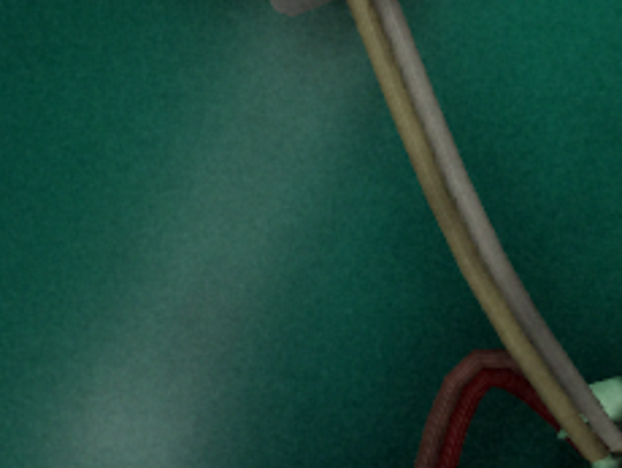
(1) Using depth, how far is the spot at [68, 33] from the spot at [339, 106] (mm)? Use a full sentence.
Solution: The Euclidean distance from the spot at [68, 33] to the spot at [339, 106] measures 32 millimeters.
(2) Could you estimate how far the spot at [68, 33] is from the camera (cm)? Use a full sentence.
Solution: Looking through the camera, the spot at [68, 33] is about 12.5 centimeters away.
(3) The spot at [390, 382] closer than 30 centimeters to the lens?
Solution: Yes
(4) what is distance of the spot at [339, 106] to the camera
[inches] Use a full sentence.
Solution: From the lens, the spot at [339, 106] is about 4.9 inches away.
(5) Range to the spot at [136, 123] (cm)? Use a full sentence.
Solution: From the viewpoint of this photo, the spot at [136, 123] is 12.4 centimeters away.
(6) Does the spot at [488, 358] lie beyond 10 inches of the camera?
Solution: No
